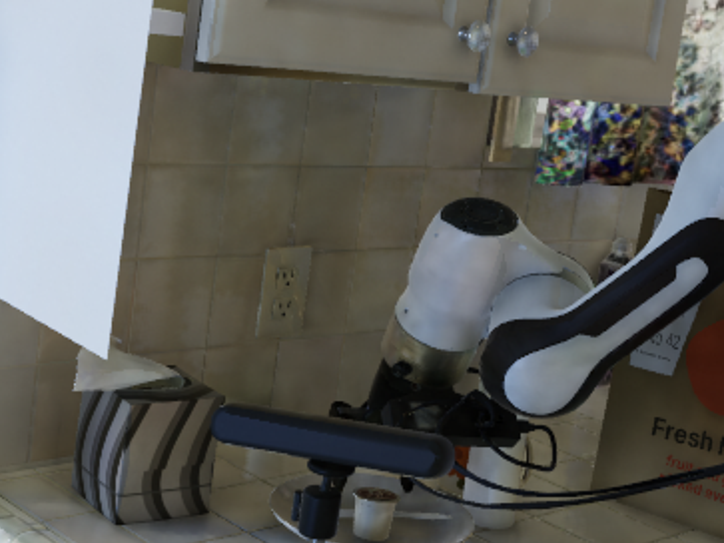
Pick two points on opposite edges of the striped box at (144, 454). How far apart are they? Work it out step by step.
Real span ~ 14.5 cm
Edges: (135, 522), (155, 379)
Apparent span = sqrt((155 - 135)**2 + (522 - 379)**2) = 144 px
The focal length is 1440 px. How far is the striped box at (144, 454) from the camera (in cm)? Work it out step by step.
Distance from the camera = focal length * real span / apparent span = 1440 * 14.5 / 144 = 145.0 cm
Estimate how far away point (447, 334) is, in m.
1.336
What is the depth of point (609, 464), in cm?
173.1
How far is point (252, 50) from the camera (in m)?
1.265
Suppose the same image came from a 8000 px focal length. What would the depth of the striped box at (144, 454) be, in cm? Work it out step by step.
Distance from the camera = focal length * real span / apparent span = 8000 * 14.5 / 144 = 805.6 cm
